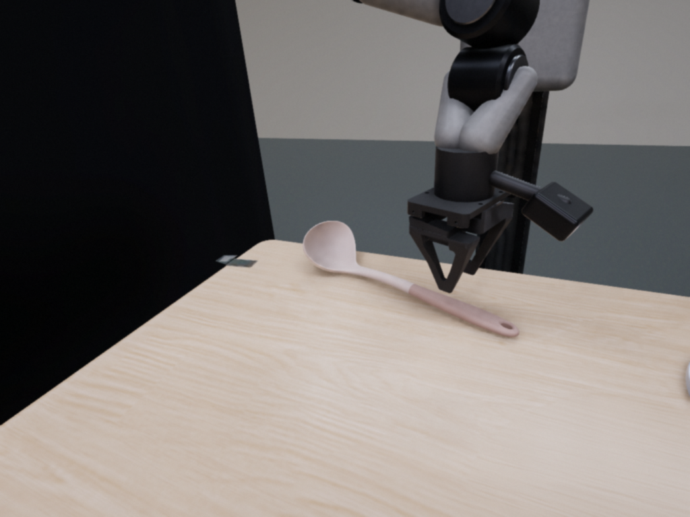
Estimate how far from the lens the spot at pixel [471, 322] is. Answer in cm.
43.9 cm

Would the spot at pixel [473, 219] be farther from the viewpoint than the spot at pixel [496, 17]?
yes

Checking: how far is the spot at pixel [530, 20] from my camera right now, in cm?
33.4 cm

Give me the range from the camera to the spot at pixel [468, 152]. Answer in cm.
35.5 cm

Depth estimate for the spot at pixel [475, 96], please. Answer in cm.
35.7 cm

